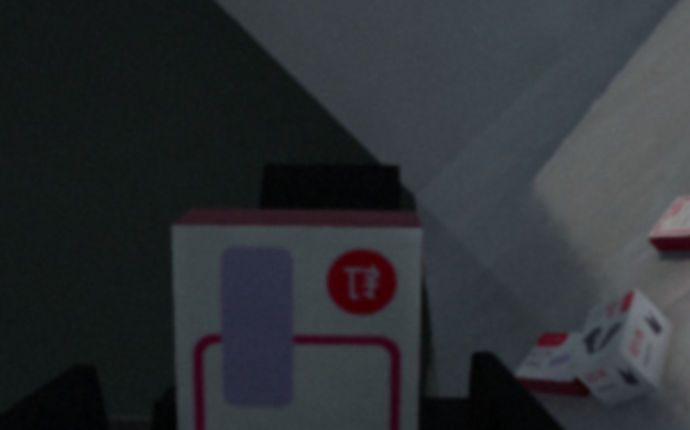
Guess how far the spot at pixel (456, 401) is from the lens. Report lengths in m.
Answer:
Around 0.210m
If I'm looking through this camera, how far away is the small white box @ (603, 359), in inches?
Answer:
Around 17.3in
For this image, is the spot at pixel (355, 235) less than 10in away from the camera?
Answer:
Yes
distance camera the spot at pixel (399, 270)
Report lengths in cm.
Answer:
Around 12.5cm
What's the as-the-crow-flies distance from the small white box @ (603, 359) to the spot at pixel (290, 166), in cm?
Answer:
Around 25.7cm
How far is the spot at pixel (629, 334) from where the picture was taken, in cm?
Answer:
Around 44.1cm
